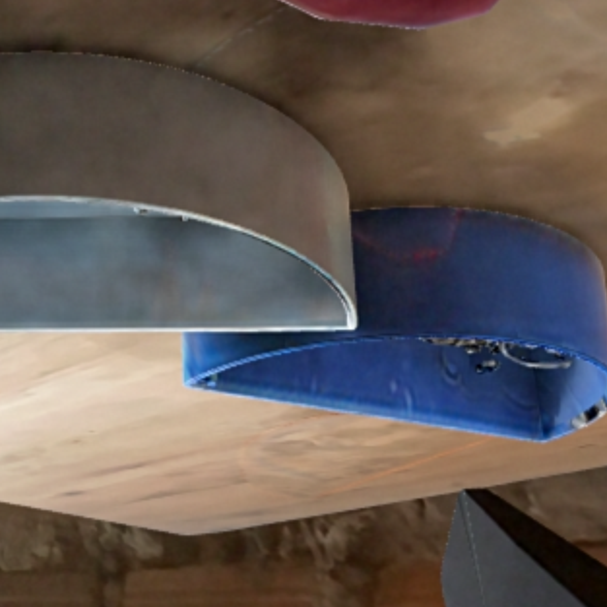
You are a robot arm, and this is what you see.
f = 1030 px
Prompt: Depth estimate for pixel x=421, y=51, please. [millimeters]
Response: Maybe 149mm.

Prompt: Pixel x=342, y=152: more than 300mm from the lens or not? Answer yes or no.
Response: no

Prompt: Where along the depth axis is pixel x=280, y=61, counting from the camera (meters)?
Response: It's 0.149m away.

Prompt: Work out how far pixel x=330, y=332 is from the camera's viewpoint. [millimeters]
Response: Maybe 181mm.

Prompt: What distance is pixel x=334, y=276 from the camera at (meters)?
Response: 0.160m or so.

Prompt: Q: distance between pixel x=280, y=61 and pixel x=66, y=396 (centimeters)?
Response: About 16.4cm.

